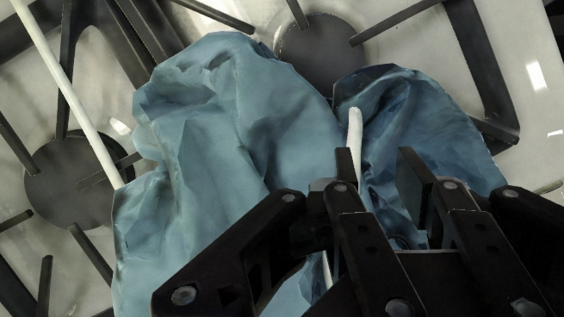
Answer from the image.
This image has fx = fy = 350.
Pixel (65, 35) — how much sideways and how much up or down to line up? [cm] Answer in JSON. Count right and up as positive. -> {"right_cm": -19.4, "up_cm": 5.2}
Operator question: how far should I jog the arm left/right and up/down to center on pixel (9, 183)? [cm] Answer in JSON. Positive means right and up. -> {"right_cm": -29.4, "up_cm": -7.7}
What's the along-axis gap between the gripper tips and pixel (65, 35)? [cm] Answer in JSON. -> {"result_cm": 8.8}
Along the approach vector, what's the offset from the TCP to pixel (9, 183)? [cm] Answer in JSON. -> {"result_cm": 11.9}
